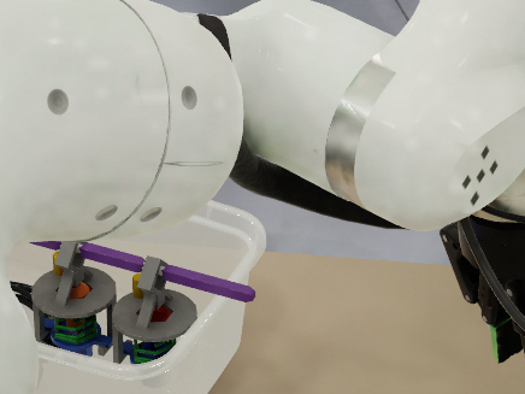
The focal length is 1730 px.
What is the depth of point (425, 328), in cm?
144.0
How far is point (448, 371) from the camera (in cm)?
139.6
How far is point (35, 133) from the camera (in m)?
0.663
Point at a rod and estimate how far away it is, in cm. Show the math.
Pixel: (231, 289)
Edges: (159, 270), (255, 296)
Span in the image = √((255 − 159)² + (296 − 270)²) = 99 px
Physical span ≈ 7.7 cm
Distance = focal length × physical span ÷ span in the image = 1730 × 7.7 ÷ 99 = 134.6 cm
